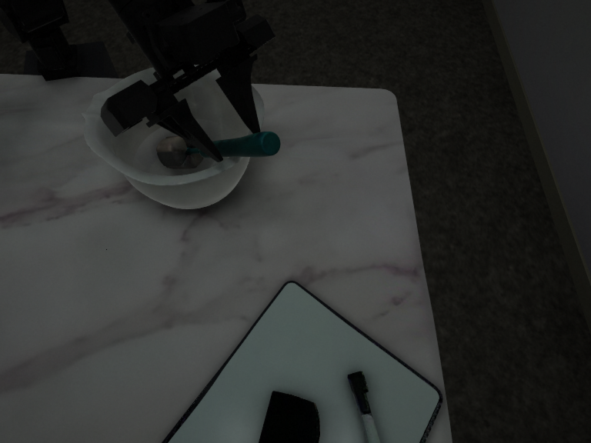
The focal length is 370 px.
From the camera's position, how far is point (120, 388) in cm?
41.9

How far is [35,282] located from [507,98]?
1.950 m

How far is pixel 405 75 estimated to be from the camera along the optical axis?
180.5 cm

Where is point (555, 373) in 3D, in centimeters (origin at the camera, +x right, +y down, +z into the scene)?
(78.0, 45.6, 112.2)

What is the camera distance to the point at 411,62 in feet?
6.096

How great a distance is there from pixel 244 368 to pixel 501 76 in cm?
196.7

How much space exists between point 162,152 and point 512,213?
134.6 cm

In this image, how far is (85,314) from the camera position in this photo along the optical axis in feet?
1.509

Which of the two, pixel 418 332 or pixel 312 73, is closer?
pixel 418 332

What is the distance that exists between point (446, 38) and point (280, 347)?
2066 mm

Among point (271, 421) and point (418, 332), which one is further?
point (418, 332)

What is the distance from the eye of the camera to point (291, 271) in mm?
499

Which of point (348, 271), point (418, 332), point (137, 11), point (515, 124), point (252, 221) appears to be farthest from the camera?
point (515, 124)

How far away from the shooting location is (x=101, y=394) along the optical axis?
1.363ft

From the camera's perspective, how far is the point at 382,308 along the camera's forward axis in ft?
1.566

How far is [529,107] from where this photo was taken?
1.622 meters

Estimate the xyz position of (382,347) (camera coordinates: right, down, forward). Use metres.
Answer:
(0.105, 0.151, 0.447)
